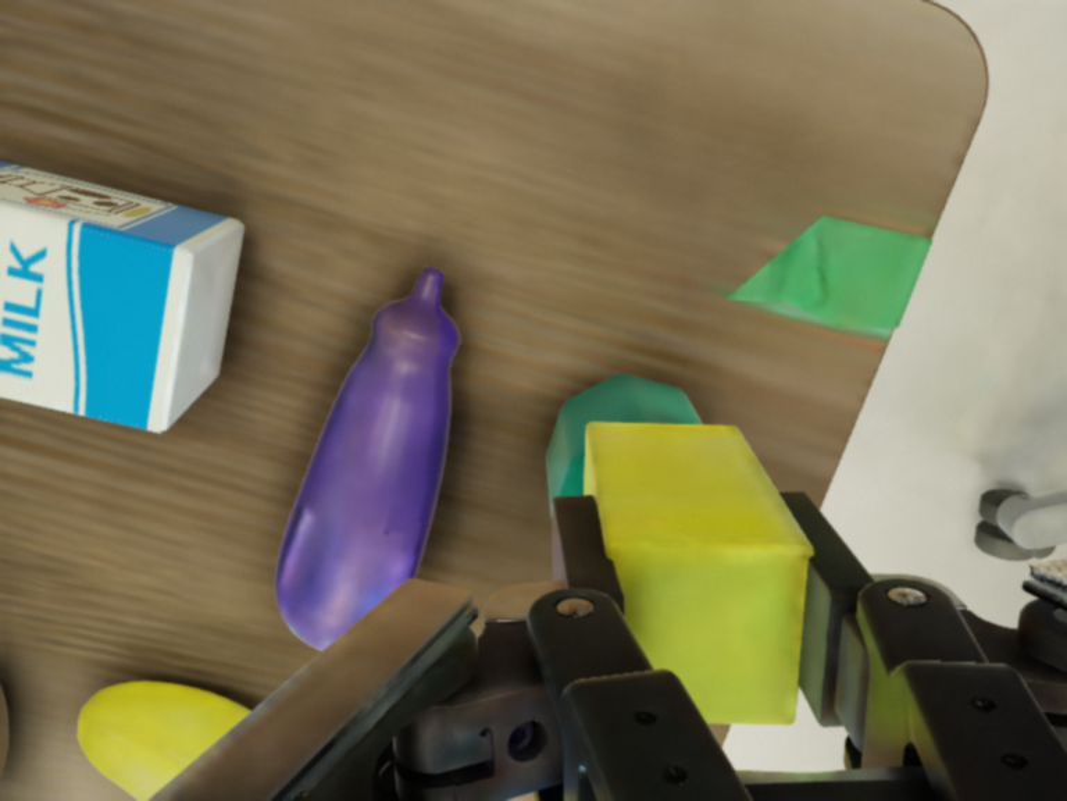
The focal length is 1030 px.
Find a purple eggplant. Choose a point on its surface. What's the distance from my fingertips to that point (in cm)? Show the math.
Where the fingertips would meet: pixel (678, 547), depth ≈ 17.7 cm
Purple eggplant: pixel (371, 524), depth ≈ 22.6 cm
Ahead = object depth - fingertip depth = 22.6 - 17.7 = 4.9 cm
Right of the fingertips ≈ -6.0 cm
Down from the fingertips ≈ 0.2 cm
Total distance = sqrt(ahead^2 + right^2 + down^2) = sqrt(4.9^2 + (-6.0)^2 + 0.2^2) = 7.7 cm
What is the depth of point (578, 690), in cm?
10.5
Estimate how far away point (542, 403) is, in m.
0.250
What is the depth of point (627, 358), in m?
0.247
